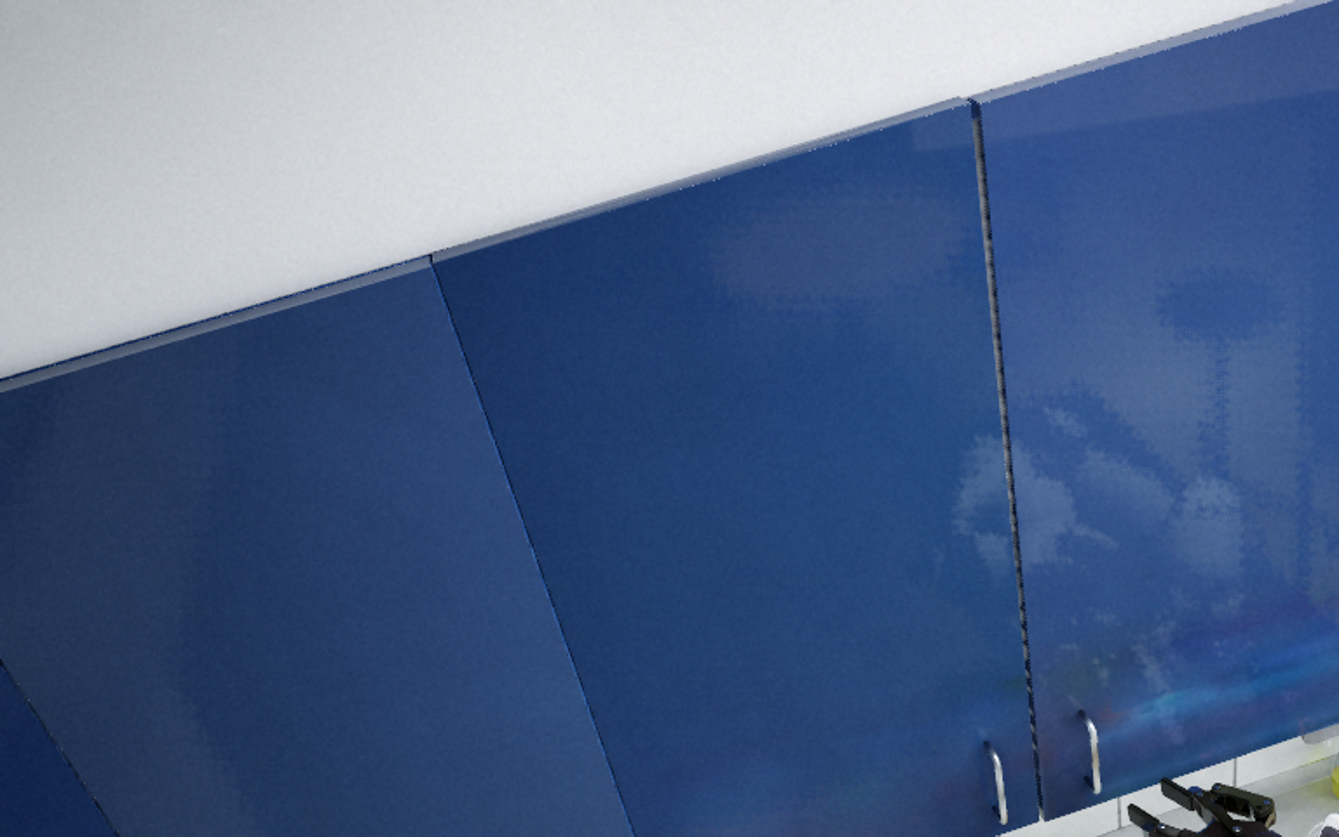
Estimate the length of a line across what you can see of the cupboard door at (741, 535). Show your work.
Physical span ~ 42.7 cm
Edges: (549, 593), (1004, 458)
Apparent span = sqrt((1004 - 549)**2 + (593 - 458)**2) = 475 px
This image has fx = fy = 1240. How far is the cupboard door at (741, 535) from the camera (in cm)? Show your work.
Distance = focal length * physical span / apparent span = 1240 * 42.7 / 475 = 111.5 cm
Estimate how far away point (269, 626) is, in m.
1.046
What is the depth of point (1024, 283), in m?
1.040
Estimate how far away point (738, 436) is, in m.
1.055
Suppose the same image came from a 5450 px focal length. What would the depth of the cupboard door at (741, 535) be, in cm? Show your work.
Distance = focal length * physical span / apparent span = 5450 * 42.7 / 475 = 489.9 cm
